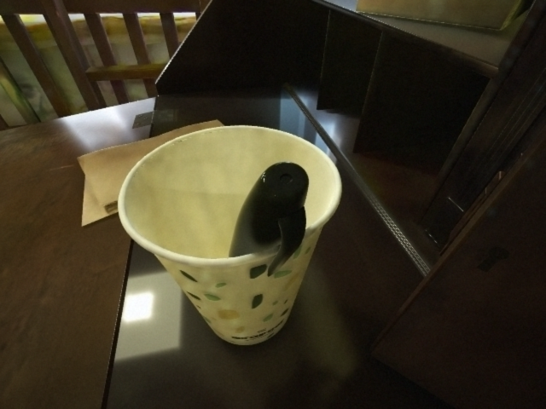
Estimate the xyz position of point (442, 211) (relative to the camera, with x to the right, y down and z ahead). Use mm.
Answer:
(129, 6, 200)

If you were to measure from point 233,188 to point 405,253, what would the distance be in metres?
0.153

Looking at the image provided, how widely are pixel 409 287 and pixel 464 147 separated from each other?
0.106 metres

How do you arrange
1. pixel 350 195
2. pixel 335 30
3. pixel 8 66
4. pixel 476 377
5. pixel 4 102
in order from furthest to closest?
pixel 4 102 > pixel 8 66 > pixel 335 30 > pixel 350 195 > pixel 476 377

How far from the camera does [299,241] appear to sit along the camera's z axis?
0.240 feet

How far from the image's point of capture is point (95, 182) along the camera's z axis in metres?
0.260

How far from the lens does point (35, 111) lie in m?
0.888

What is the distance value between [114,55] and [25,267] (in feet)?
2.855

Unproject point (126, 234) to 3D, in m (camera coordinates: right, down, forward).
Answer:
(-0.127, 0.026, 0.227)

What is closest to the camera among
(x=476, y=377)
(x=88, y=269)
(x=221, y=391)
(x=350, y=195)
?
(x=476, y=377)

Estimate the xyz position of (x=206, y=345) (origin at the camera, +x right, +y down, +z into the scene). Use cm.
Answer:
(-4.1, 8.8, 16.4)

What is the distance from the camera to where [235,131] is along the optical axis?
0.141 metres

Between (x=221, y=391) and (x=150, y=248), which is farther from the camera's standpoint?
(x=221, y=391)

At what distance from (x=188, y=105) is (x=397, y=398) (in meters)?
0.433

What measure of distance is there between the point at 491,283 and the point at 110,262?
236 mm

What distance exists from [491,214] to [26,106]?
1.197m

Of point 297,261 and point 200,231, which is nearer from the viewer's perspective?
point 297,261

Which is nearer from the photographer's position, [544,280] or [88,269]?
[544,280]

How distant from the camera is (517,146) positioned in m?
0.146

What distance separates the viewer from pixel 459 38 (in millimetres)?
190

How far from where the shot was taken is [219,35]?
1.339 ft

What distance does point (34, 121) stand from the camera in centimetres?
87.8

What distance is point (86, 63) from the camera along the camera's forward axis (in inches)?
30.02
